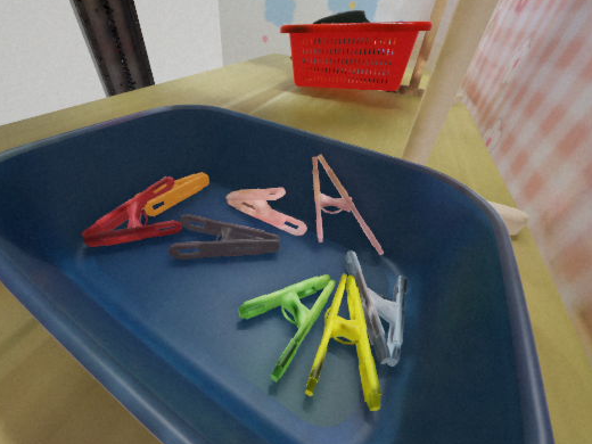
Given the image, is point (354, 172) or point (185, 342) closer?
point (185, 342)

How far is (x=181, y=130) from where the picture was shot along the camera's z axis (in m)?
0.205

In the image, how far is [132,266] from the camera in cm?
15.5

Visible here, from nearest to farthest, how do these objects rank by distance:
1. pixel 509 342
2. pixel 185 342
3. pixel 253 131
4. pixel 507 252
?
pixel 509 342 → pixel 507 252 → pixel 185 342 → pixel 253 131

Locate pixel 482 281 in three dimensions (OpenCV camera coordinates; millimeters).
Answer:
(78, 25, 108)

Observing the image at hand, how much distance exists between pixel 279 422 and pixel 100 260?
0.144m

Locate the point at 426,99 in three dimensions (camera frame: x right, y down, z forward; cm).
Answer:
(9.6, -9.1, 18.0)

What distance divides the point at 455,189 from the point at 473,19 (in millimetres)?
105

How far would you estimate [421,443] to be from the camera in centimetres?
8.9

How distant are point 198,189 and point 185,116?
0.063 metres

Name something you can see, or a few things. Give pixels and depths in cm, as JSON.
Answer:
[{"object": "yellow clothespin", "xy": [352, 326], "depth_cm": 12.9}, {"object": "red clothespin", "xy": [109, 237], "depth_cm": 15.5}, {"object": "red plastic basket", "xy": [392, 33], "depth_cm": 39.7}, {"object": "green clothespin", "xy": [280, 296], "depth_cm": 13.7}, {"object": "dark gray clothespin", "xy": [266, 241], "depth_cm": 16.4}, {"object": "yellow-orange clothespin", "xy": [183, 189], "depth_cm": 20.0}]

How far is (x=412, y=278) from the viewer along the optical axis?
16.6 centimetres

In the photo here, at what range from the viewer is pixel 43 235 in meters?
0.138

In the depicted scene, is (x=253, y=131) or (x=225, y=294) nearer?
(x=225, y=294)

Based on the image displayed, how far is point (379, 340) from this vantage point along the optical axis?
12.6cm

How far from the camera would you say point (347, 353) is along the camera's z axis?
13.2cm

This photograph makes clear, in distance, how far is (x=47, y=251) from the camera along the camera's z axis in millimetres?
136

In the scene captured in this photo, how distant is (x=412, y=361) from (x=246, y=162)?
0.179 m
